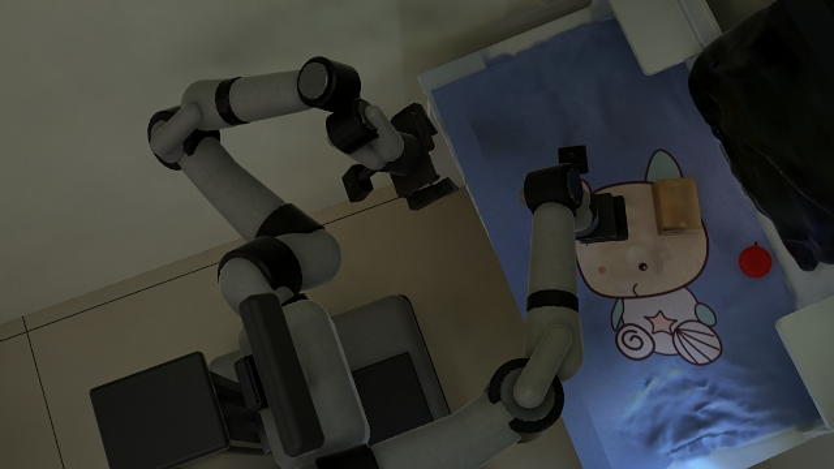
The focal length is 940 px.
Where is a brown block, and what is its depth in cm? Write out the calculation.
Pixel: (674, 201)
Edge pixels: (672, 178), (680, 234)
Size in the image = sqrt((680 - 672)^2 + (234 - 178)^2) = 57 px
Real size ≈ 9.1 cm
Depth = focal length * real size / size in the image = 940 * 9.1 / 57 = 150.1 cm
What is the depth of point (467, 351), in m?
2.23
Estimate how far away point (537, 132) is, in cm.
159.0
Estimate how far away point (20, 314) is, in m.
2.25
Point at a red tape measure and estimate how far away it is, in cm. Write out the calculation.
Pixel: (755, 266)
Edge pixels: (743, 250), (767, 274)
Size in the image = sqrt((767 - 743)^2 + (274 - 250)^2) = 34 px
Real size ≈ 5.3 cm
Depth = focal length * real size / size in the image = 940 * 5.3 / 34 = 146.5 cm
